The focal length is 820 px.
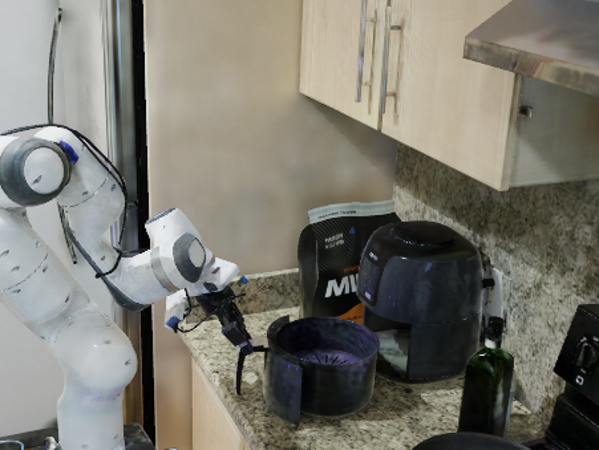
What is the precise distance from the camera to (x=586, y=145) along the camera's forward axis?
1.388m

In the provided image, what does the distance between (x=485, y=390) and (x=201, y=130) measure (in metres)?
0.913

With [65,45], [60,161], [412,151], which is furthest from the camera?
[65,45]

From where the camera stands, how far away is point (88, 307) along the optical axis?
4.649 feet

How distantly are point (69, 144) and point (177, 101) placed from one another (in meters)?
0.620

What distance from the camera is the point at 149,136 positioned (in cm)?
192.3

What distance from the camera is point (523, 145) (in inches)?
52.46

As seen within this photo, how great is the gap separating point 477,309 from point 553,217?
0.995ft

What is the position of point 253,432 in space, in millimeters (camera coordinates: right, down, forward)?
(-95, 426, 1677)

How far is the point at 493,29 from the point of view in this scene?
111.9 cm

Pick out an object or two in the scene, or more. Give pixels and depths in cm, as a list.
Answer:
- black air fryer (417, 256): 175.7 cm
- fridge (86, 33): 204.1 cm
- fryer drawer (299, 364): 167.8 cm
- dark glass bottle (484, 390): 152.0 cm

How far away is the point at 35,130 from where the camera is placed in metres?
2.735

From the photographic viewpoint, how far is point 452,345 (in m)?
1.819

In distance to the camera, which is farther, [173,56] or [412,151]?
[412,151]

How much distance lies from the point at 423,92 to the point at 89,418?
2.725 feet

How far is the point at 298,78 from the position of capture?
2.022 m

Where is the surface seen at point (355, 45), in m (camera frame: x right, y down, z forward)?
(0.119, -0.382, 1.739)

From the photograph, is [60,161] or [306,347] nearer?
[60,161]
